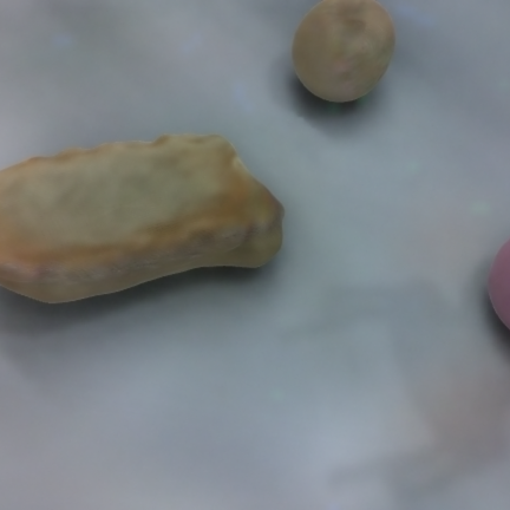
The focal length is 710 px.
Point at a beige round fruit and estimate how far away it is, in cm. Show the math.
Position in the image: (354, 47)
Edges: (291, 50), (394, 50)
Span in pixels = 394 - 291 = 103 px
Actual span ≈ 5.7 cm
Distance = focal length · actual span / span in pixels = 710 · 5.7 / 103 = 39.3 cm
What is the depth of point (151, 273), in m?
0.32
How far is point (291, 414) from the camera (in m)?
0.32
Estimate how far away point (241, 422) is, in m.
0.32
